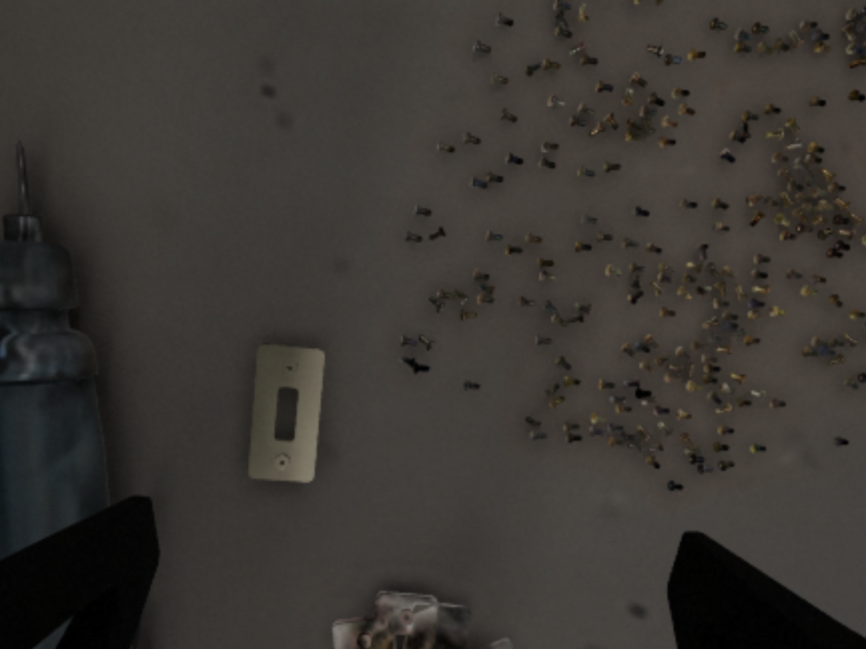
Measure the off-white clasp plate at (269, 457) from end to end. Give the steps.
Real size ≈ 4.7 cm
Opposite edges: (281, 480), (291, 346)
Size in the image = √((291 - 281)² + (480 - 346)²) = 134 px
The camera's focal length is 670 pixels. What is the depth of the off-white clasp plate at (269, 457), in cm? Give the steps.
Depth = focal length · real size / size in the image = 670 · 4.7 / 134 = 23.5 cm
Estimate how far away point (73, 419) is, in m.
0.202
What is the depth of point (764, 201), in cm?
24.5
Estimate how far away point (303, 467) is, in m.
0.234
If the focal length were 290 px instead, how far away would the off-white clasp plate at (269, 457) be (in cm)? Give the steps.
Depth = focal length · real size / size in the image = 290 · 4.7 / 134 = 10.2 cm
